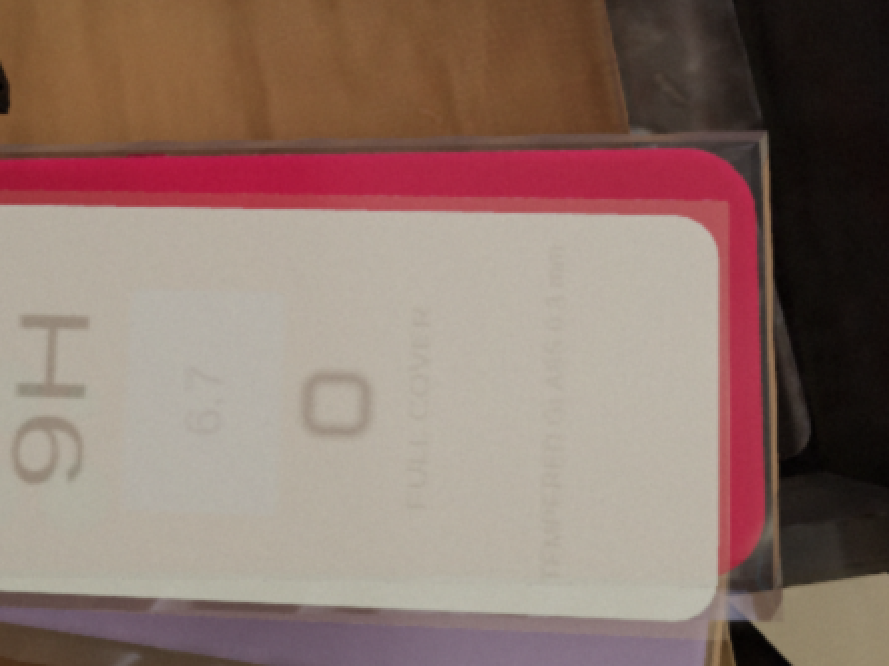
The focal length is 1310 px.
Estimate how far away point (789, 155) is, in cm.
40.2
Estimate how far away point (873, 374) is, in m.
0.348
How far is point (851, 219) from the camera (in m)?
0.348
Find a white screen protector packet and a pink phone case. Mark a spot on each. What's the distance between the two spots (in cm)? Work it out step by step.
White screen protector packet: at (283, 468), depth ≈ 24.7 cm
Pink phone case: at (558, 167), depth ≈ 24.9 cm
Difference across the image ≈ 7.7 cm
Depth difference = 24.9 − 24.7 = 0.2 cm
Straight-line distance = √(difference across the image² + depth difference²) = √(7.7² + 0.2²) = 7.7 cm
